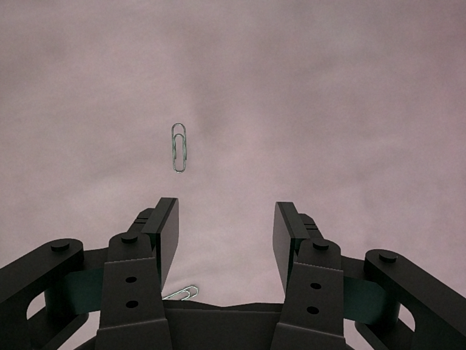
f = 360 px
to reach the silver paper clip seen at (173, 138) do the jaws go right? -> no
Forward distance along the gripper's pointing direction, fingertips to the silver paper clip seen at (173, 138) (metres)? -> Still 0.060 m.
